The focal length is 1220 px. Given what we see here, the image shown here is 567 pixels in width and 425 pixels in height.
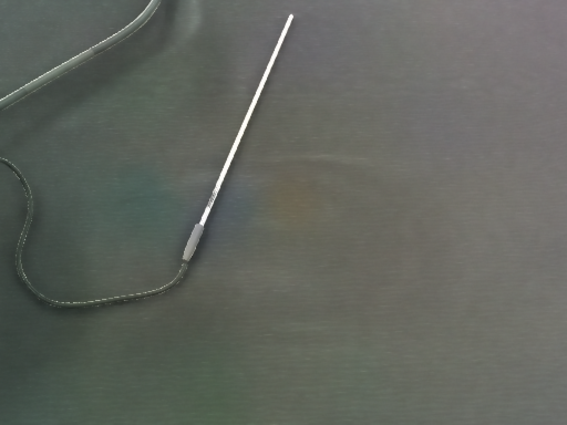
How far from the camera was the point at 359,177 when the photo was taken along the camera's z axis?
83.9cm

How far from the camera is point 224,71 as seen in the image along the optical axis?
3.009 ft

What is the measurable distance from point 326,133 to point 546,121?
0.538 ft

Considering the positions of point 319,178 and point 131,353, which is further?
point 319,178

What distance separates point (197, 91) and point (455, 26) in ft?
0.73

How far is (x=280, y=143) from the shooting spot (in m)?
0.86

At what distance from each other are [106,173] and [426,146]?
225 millimetres

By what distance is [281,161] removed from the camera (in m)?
0.85

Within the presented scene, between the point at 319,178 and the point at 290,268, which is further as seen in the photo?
the point at 319,178

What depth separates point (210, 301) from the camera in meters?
0.75

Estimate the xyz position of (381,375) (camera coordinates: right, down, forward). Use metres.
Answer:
(0.057, 0.095, 0.715)

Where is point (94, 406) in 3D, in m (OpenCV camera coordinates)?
(-0.106, 0.109, 0.687)

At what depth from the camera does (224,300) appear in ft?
2.46

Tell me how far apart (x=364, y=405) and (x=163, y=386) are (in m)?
0.12

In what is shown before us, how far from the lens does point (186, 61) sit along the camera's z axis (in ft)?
3.03

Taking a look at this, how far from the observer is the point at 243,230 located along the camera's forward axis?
79.6cm

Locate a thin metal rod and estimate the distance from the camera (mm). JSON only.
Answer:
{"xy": [195, 240], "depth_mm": 779}

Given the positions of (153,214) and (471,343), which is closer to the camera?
(471,343)
